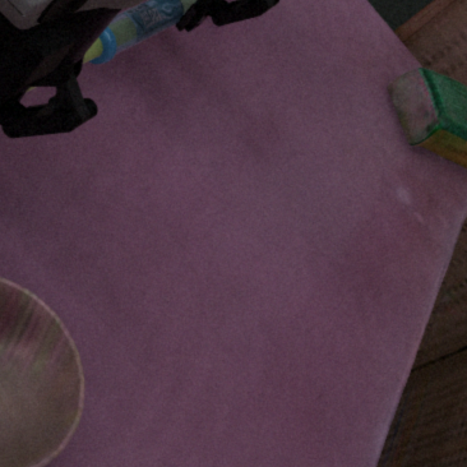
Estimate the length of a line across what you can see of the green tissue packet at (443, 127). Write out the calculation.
Physical span ≈ 9.7 cm
Endpoints: (433, 152), (462, 84)
Apparent span = sqrt((462 - 433)^2 + (152 - 84)^2) = 74 px
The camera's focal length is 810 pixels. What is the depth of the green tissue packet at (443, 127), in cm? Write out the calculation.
Depth = focal length * physical span / apparent span = 810 * 9.7 / 74 = 106.2 cm
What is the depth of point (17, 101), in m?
0.509
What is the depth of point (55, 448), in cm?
45.2
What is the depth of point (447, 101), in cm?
96.4
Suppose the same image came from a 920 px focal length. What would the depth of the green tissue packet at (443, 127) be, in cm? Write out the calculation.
Depth = focal length * physical span / apparent span = 920 * 9.7 / 74 = 120.6 cm
